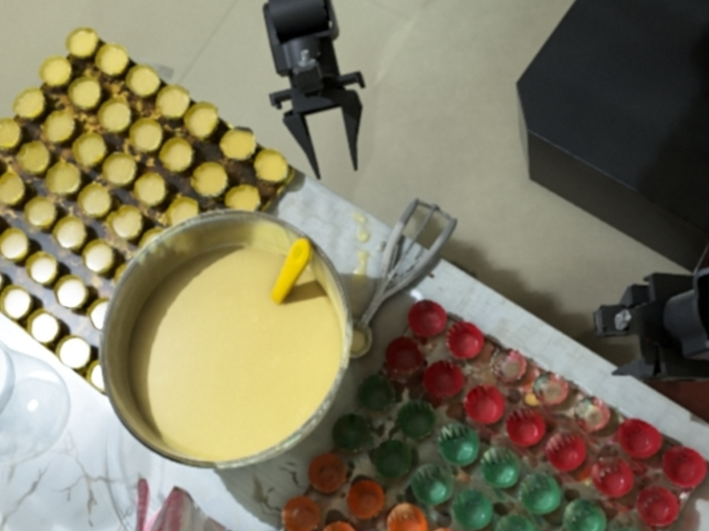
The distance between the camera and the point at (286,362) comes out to 4.5 ft.
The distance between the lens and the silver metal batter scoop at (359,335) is 4.7 ft.
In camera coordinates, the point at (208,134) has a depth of 5.0 ft.
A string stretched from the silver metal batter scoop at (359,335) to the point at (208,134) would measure 1.0 ft.
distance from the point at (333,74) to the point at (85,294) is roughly 1.3 ft
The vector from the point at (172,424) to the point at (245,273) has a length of 0.6 ft.
